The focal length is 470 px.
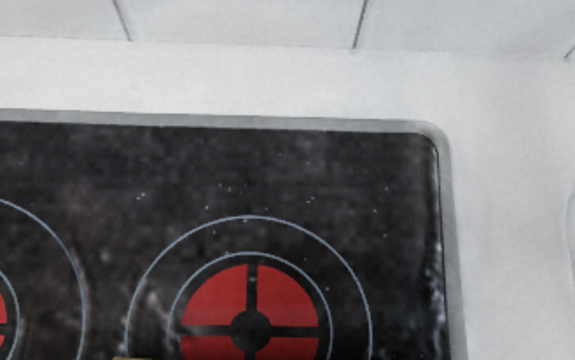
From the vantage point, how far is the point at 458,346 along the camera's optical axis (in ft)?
0.560

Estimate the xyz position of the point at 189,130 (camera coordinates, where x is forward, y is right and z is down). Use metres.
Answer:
(0.204, -0.041, -0.018)

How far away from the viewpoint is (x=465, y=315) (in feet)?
0.594

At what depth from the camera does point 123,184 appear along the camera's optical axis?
0.192 m

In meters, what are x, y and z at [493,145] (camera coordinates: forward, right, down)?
(0.212, 0.090, -0.012)

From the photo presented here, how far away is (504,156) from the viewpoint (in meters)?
0.211

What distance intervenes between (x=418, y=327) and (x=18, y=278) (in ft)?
0.502

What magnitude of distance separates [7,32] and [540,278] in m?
0.249

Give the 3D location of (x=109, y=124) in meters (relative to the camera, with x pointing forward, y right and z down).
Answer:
(0.203, -0.074, -0.020)

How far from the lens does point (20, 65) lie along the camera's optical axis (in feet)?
0.712

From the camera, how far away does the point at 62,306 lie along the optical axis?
6.75 inches

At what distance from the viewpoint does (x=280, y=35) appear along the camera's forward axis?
0.726 feet

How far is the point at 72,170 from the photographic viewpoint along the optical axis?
0.194 meters

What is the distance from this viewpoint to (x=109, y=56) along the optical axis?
0.725 ft
